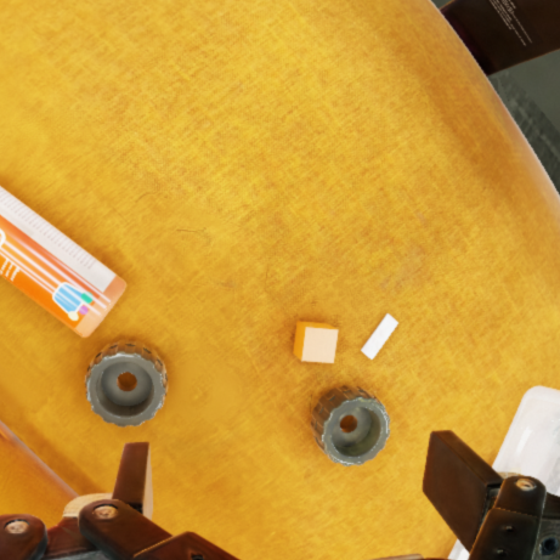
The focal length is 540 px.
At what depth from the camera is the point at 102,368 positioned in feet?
1.166

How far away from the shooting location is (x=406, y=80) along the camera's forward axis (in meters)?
0.424

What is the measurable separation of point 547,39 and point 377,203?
0.730 ft

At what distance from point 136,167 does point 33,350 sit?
15.8 centimetres

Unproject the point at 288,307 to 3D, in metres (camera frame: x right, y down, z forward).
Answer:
(0.006, 0.021, 0.414)

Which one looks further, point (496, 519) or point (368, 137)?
point (368, 137)

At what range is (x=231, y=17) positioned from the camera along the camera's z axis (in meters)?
0.380

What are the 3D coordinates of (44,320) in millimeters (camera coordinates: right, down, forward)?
(-173, 27, 372)

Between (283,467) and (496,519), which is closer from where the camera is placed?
(496,519)

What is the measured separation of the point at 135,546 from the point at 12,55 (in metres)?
0.377

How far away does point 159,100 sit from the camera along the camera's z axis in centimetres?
37.4

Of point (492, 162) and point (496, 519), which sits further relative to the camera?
point (492, 162)

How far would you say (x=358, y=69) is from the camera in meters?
0.411

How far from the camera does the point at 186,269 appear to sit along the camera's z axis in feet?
1.288

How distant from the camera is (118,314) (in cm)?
38.4

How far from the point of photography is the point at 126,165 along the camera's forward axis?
37.4cm

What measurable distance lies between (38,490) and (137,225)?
202mm
